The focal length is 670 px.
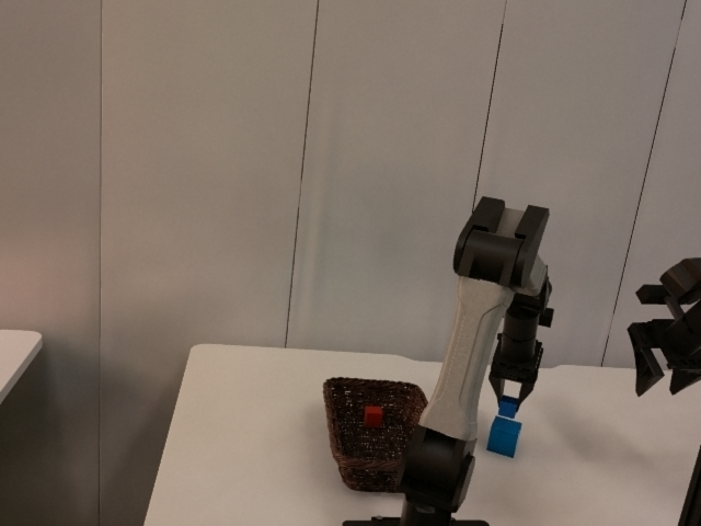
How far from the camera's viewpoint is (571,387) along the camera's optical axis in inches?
61.07

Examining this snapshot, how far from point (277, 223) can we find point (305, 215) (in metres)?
0.064

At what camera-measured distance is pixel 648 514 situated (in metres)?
1.093

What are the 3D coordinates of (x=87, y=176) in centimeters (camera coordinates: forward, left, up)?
(143.3, 56.7, 18.5)

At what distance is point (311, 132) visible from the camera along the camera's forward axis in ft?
4.764

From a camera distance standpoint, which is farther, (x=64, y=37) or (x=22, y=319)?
(x=22, y=319)

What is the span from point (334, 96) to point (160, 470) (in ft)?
2.731

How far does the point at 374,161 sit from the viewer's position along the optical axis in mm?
1488

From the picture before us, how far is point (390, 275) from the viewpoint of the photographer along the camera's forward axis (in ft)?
5.141

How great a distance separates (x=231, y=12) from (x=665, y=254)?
3.811 feet

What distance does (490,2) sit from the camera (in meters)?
1.419

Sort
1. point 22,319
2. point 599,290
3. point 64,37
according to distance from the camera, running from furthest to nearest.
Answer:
point 599,290
point 22,319
point 64,37

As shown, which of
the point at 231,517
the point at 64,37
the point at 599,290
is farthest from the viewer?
the point at 599,290

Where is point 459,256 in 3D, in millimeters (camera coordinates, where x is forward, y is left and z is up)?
(847, -139, 8)

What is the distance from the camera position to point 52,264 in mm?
1477

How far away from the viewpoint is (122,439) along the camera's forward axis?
1.615m

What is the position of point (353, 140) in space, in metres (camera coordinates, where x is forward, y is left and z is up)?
(1.470, -0.006, 0.270)

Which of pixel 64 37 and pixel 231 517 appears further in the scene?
pixel 64 37

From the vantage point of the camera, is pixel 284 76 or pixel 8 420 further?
pixel 8 420

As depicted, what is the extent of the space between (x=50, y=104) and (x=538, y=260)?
103.4 cm

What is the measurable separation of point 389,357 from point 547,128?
64.4 centimetres

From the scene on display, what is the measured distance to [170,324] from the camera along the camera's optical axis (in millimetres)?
1538

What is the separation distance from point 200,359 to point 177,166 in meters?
0.426
